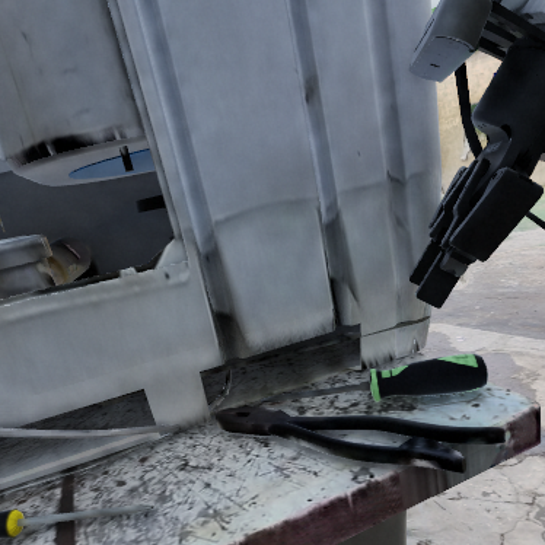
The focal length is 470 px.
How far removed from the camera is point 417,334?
1.609 feet

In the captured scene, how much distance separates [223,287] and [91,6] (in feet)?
0.724

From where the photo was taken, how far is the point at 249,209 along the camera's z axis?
397mm

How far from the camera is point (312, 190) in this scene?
41.2 centimetres

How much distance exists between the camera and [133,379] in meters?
0.395

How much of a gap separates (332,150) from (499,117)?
132 millimetres

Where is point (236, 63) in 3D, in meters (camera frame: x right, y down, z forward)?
(-0.027, -0.155, 0.383)

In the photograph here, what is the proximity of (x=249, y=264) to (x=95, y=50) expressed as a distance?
0.624 ft

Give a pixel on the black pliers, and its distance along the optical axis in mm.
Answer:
[420, 453], 303 mm

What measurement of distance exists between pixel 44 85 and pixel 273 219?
7.66 inches

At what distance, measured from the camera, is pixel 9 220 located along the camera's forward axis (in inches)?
28.07

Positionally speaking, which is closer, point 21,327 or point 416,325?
point 21,327

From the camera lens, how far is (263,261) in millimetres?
409

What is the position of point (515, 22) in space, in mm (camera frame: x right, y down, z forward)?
(147, -148, 307)

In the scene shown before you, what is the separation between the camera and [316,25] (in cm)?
39.9

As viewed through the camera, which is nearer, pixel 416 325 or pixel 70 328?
pixel 70 328

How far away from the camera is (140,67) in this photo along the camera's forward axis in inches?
14.32

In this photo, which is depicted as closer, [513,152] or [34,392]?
[513,152]
